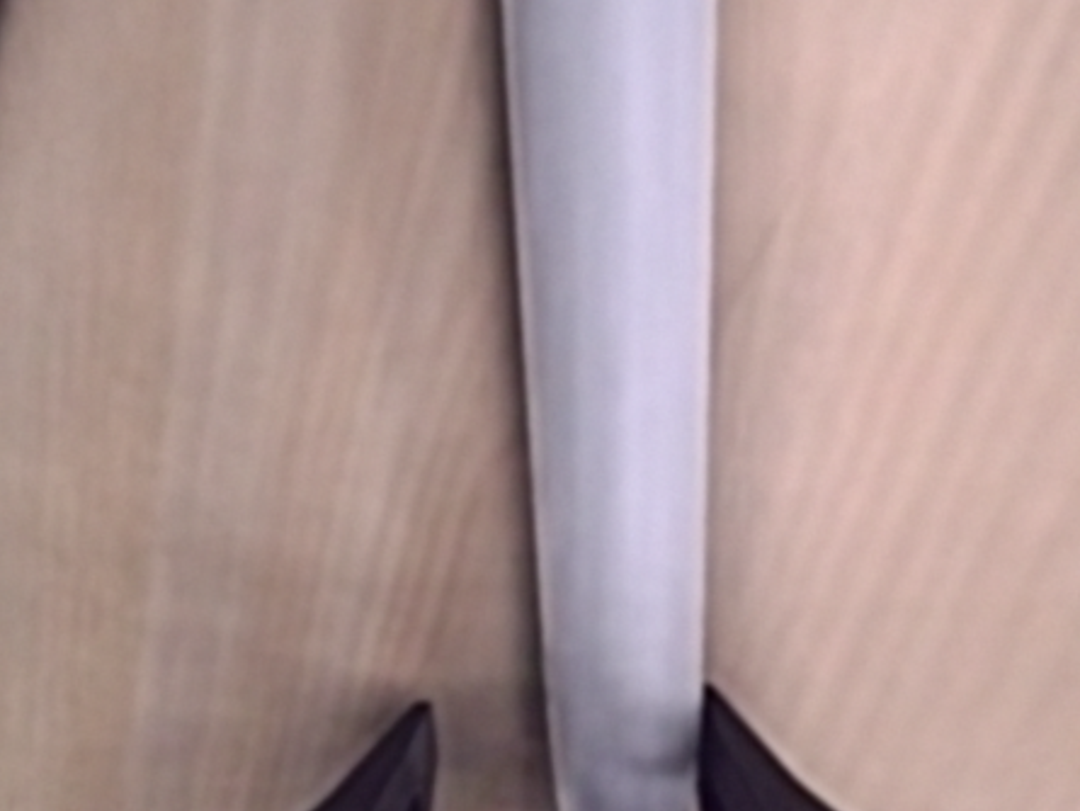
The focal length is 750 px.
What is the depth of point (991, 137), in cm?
10.4
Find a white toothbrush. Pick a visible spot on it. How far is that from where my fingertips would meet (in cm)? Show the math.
Where the fingertips would meet: pixel (563, 720), depth ≈ 13.2 cm
White toothbrush: pixel (627, 8), depth ≈ 7.7 cm
Ahead = object depth − fingertip depth = 7.7 − 13.2 = -5.5 cm
Right of the fingertips ≈ 0.8 cm
Down from the fingertips ≈ -9.0 cm
Total distance = √(ahead² + right² + down²) = √((-5.5)² + 0.8² + (-9.0)²) = 10.6 cm
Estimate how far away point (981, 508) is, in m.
0.122
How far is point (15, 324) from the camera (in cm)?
11.1
